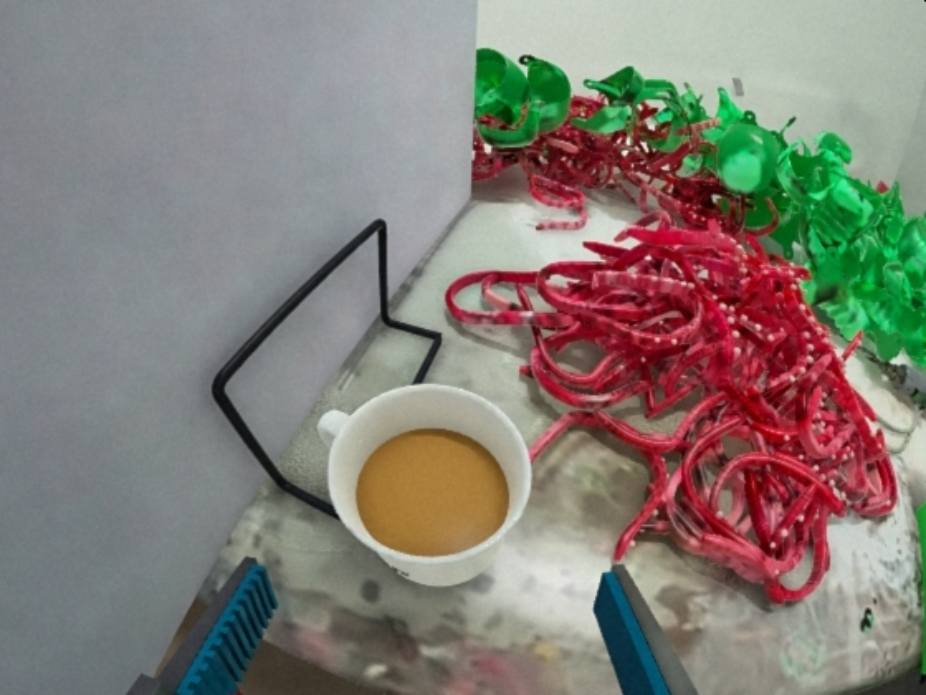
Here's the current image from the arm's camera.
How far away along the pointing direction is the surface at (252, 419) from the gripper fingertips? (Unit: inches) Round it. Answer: 4 inches
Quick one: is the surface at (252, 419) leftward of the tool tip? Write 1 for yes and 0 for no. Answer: 1
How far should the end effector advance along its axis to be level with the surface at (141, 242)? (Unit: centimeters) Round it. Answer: 3 centimeters
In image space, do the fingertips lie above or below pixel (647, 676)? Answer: above
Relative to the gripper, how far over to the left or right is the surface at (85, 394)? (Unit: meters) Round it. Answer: left by 0.12 meters
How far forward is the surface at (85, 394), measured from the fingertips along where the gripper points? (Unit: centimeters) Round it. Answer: 1 centimeter
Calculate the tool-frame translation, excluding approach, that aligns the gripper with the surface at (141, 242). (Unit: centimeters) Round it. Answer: left by 10 centimeters / up by 10 centimeters
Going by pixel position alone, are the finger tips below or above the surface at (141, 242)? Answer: below
